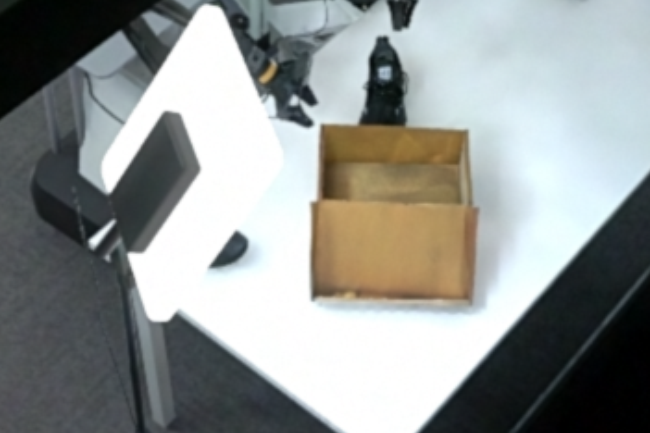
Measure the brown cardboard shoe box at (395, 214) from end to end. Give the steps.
True size ≈ 34.2 cm
Opposite edges: (311, 212), (477, 217)
Size in the image = sqrt((477 - 311)^2 + (217 - 212)^2) = 166 px
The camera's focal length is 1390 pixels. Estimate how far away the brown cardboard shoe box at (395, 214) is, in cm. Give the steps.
Depth = focal length * true size / size in the image = 1390 * 34.2 / 166 = 286.4 cm
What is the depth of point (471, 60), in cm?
330.9
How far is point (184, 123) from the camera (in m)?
2.002
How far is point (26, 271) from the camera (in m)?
3.743
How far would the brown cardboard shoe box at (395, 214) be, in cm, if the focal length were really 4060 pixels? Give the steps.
Depth = focal length * true size / size in the image = 4060 * 34.2 / 166 = 836.5 cm
